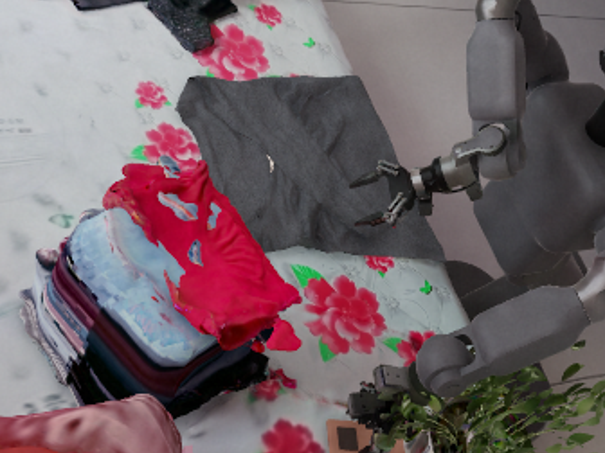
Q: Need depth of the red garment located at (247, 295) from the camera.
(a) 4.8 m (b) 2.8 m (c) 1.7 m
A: c
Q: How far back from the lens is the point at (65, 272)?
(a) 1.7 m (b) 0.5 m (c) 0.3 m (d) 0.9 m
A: a
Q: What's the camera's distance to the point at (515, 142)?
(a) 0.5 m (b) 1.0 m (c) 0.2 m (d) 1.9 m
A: d
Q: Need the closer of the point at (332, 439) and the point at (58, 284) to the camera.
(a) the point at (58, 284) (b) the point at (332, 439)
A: a
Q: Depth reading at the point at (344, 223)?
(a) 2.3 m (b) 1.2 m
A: a
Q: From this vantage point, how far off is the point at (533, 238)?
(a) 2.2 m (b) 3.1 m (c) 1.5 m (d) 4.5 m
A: a
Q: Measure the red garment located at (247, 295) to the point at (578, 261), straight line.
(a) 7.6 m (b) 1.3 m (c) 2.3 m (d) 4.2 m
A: b
